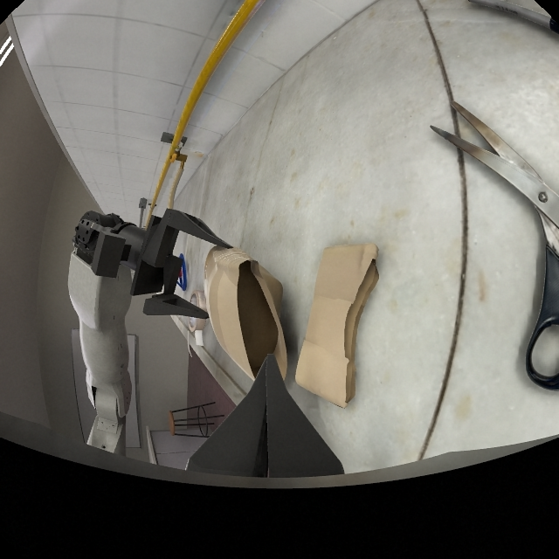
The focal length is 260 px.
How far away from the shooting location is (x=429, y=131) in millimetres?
147

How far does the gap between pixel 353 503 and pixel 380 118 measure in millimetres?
249

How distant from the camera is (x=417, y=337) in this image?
0.150 m

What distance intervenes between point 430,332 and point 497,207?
0.286 feet

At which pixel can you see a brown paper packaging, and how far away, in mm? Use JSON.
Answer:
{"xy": [257, 313], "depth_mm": 250}

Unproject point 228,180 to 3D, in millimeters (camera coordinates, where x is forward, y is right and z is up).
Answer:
(523, -109, 212)

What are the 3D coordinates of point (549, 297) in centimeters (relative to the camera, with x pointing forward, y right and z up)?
(7.5, 12.7, -0.8)

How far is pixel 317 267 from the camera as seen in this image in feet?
0.807

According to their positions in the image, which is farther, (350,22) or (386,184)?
(350,22)

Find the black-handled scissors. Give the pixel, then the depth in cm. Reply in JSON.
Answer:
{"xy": [549, 311], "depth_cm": 7.4}

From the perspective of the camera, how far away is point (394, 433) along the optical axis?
0.488 ft

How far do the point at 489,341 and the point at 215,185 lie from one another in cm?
63.5

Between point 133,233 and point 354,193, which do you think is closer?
point 354,193

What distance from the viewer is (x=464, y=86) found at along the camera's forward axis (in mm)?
116

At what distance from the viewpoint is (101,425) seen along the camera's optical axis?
467 millimetres

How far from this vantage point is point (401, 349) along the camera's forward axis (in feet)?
0.521

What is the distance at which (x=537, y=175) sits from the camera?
8.1cm

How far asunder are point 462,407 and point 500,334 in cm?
4.8

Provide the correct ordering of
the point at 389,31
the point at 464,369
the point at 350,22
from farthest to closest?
the point at 350,22
the point at 389,31
the point at 464,369

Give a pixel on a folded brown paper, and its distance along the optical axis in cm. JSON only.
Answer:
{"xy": [324, 337], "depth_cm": 20.3}

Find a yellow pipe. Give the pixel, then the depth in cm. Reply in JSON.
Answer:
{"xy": [201, 81], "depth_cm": 36.2}
